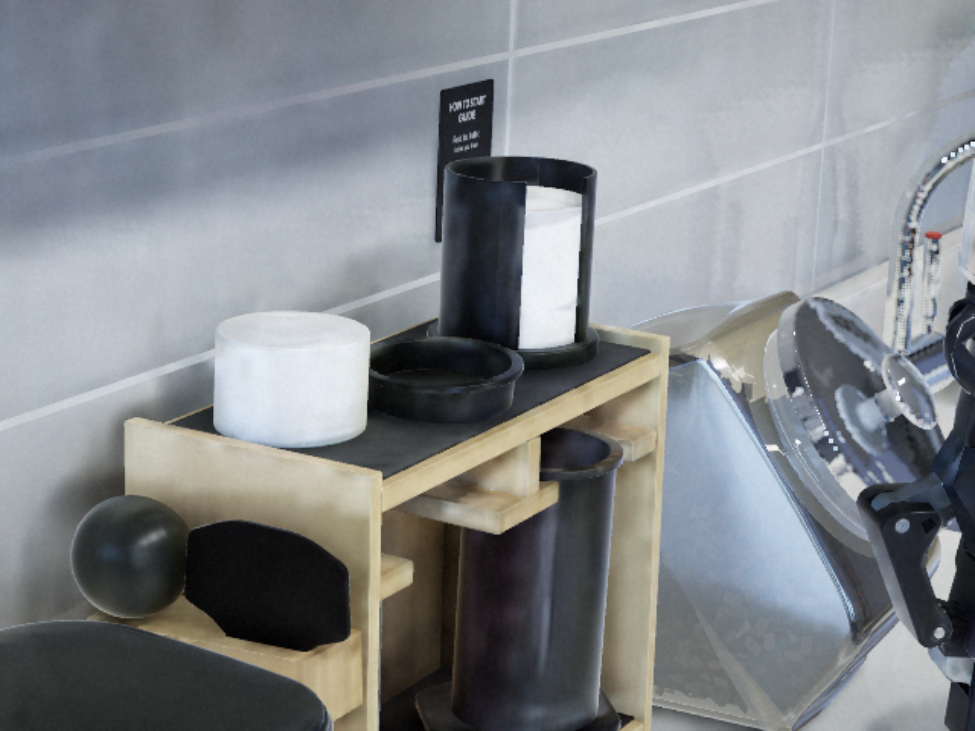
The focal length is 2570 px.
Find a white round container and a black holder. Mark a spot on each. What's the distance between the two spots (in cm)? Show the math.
White round container: at (274, 384), depth ≈ 100.4 cm
Black holder: at (535, 312), depth ≈ 112.8 cm
Offset in the image plane ≈ 10.8 cm
Depth offset = 112.8 − 100.4 = 12.4 cm
Distance = √(offset in the image plane² + depth offset²) = √(10.8² + 12.4²) = 16.4 cm
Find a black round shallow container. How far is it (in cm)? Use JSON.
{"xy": [456, 376], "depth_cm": 110.0}
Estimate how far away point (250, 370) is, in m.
1.005
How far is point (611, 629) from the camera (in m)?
1.219
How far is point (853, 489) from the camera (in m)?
1.182
